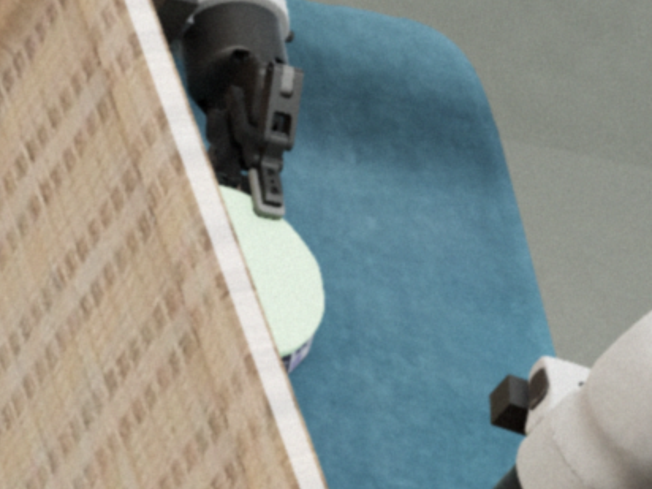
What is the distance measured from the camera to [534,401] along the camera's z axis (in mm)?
2807

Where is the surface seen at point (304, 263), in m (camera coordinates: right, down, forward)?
(-0.015, 0.013, 2.996)

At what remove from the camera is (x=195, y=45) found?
307.2 centimetres

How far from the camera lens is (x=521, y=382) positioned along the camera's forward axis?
2.829m

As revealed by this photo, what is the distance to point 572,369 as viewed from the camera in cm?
282.2

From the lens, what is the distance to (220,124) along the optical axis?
10.029 feet

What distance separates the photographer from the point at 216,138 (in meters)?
3.059

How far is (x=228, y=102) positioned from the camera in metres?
3.047

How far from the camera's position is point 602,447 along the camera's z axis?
106.86 inches

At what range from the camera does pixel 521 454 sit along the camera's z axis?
109.23 inches
